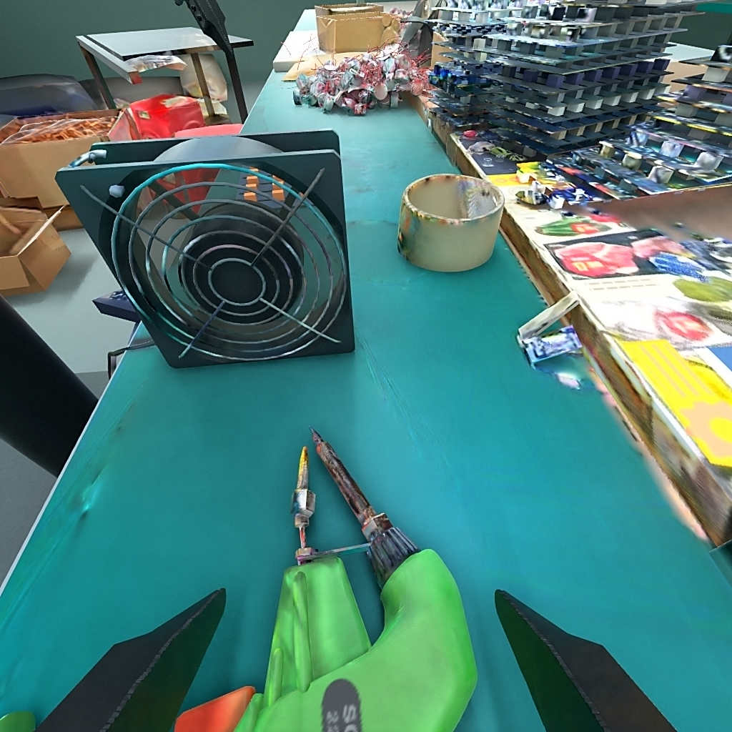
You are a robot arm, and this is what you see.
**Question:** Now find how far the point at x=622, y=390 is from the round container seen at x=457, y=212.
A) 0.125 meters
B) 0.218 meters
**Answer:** B) 0.218 meters

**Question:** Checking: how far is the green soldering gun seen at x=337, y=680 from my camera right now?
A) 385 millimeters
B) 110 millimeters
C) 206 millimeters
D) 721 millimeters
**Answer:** B) 110 millimeters

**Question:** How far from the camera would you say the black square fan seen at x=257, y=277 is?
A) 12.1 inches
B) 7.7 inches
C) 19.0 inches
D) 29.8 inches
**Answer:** B) 7.7 inches

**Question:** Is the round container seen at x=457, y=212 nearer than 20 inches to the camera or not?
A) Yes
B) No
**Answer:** A) Yes

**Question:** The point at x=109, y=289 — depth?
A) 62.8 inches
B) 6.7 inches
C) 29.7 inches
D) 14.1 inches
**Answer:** A) 62.8 inches

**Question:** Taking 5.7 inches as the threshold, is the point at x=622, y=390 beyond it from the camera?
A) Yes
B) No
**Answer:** A) Yes

